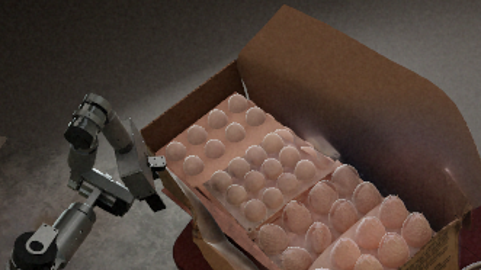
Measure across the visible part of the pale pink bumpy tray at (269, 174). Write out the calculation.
Real size: about 23.5 cm
Edge pixels: (225, 207), (303, 150)
Size in the image = sqrt((303 - 225)^2 + (207 - 150)^2) = 97 px
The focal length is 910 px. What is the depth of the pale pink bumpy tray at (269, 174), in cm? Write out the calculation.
Depth = focal length * real size / size in the image = 910 * 23.5 / 97 = 220.5 cm
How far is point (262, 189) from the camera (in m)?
2.104
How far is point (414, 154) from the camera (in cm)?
203.5
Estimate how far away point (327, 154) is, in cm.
227.0
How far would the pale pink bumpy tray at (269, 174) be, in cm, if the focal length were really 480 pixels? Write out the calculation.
Depth = focal length * real size / size in the image = 480 * 23.5 / 97 = 116.3 cm
